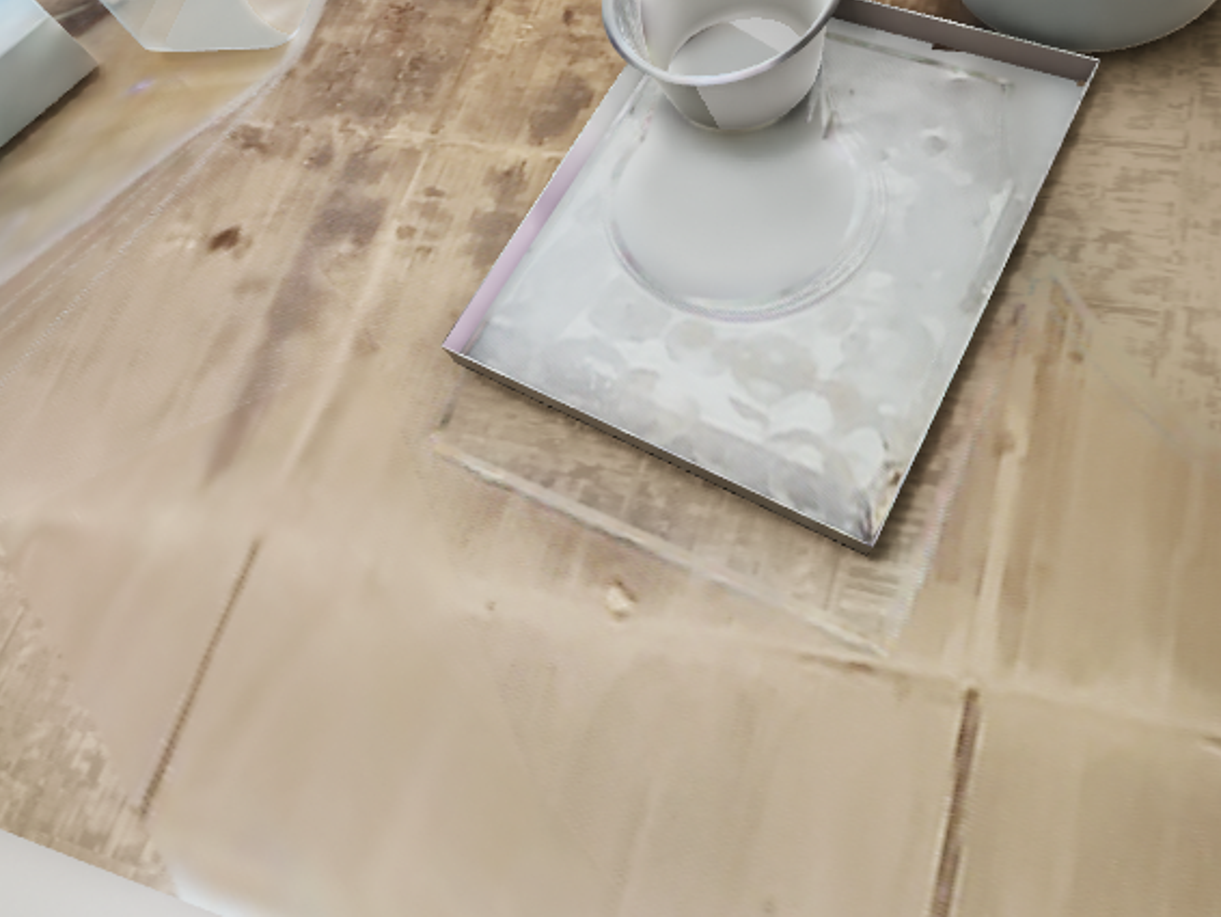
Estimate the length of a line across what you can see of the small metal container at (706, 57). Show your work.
True size ≈ 12.8 cm
Edge pixels: (621, 57), (821, 57)
Size in the image = 821 − 621 = 200 px
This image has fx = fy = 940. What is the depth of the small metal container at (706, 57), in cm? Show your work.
Distance = focal length × true size ÷ size in the image = 940 × 12.8 ÷ 200 = 60.2 cm
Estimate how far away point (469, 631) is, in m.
0.53
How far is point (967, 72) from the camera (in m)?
0.62
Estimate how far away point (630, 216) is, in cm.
61.1
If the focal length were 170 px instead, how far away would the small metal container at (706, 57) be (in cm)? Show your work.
Distance = focal length × true size ÷ size in the image = 170 × 12.8 ÷ 200 = 10.9 cm
